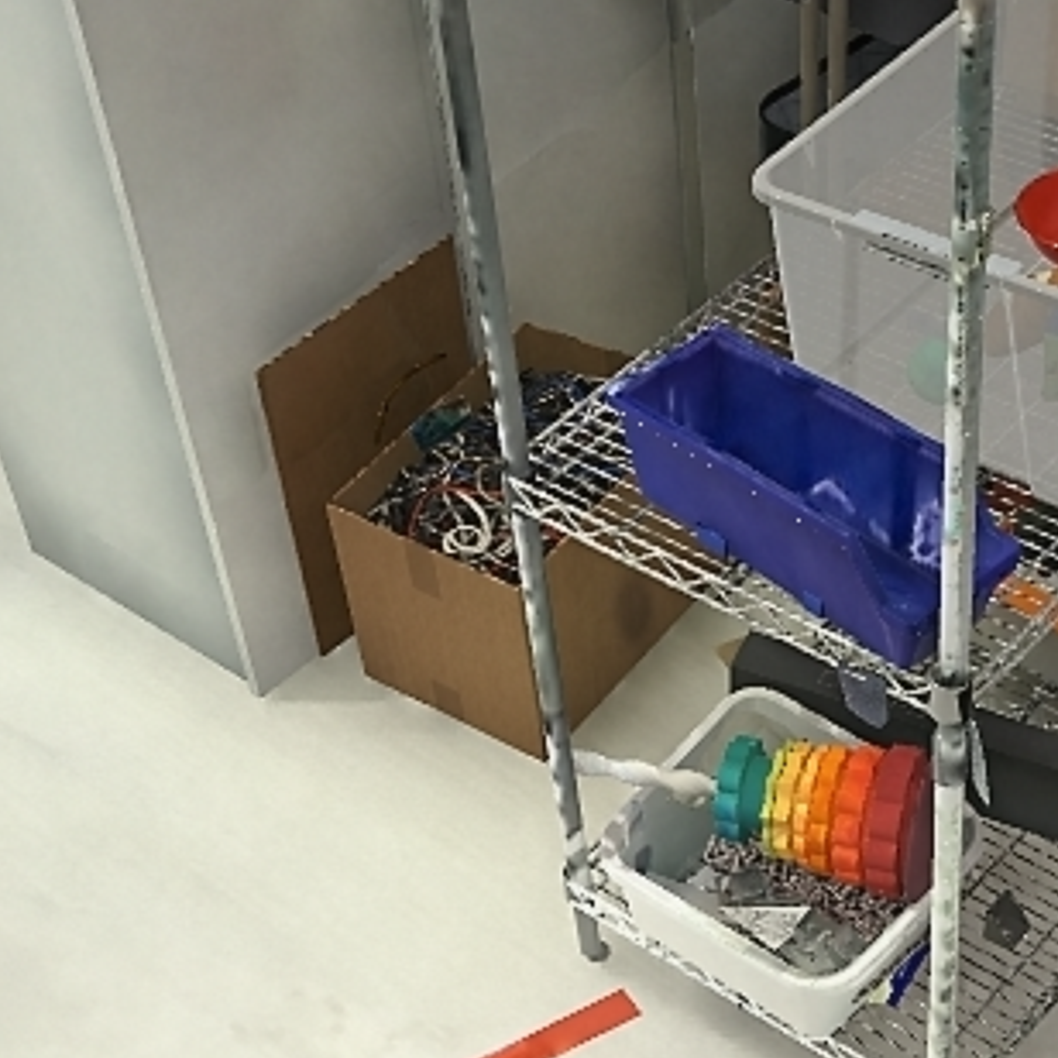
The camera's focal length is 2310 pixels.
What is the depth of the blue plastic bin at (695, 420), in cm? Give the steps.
Actual size: about 17.5 cm
Edge pixels: (745, 563), (851, 392)
Apparent size = sqrt((851 - 745)^2 + (563 - 392)^2) = 201 px
Distance from the camera = focal length * actual size / apparent size = 2310 * 17.5 / 201 = 201.1 cm
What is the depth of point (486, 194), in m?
1.963
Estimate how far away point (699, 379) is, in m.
2.116
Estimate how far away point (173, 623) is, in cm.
314.8
